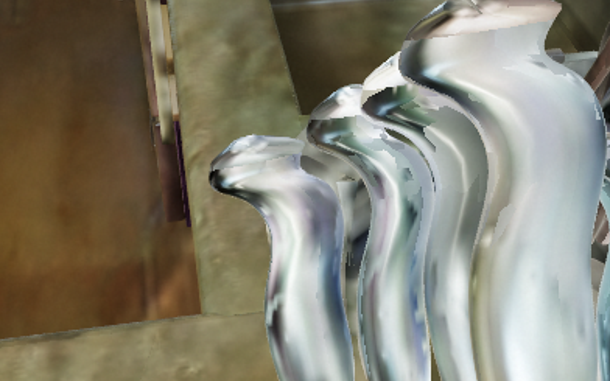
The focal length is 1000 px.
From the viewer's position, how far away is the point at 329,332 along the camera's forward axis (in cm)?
27.6

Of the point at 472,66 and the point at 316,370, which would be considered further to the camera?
the point at 316,370

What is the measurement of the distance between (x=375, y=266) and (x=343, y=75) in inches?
35.94

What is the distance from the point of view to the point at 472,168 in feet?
0.73

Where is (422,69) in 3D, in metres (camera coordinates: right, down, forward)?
(0.022, -0.023, 0.187)

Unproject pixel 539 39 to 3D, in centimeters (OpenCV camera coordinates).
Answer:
(4.4, -2.8, 18.8)

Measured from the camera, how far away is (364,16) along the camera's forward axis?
1.26 meters

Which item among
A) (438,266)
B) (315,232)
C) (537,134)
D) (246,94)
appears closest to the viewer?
(537,134)

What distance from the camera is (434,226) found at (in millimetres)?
228

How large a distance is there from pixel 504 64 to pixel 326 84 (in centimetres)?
94.6

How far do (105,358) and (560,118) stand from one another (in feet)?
1.36

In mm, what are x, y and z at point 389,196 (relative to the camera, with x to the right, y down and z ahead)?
(21, 2, 243)

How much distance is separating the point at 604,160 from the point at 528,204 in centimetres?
1.8

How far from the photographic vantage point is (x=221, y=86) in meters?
0.78

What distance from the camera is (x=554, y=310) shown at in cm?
19.0

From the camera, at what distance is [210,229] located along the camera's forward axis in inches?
25.23

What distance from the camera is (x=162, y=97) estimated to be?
1.49 m

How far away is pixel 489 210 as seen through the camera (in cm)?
19.2

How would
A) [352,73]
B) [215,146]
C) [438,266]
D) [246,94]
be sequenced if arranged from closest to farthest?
1. [438,266]
2. [215,146]
3. [246,94]
4. [352,73]

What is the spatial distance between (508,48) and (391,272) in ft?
0.25

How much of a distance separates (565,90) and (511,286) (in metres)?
0.04

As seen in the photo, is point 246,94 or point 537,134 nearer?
point 537,134

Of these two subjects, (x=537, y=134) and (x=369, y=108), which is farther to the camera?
(x=369, y=108)
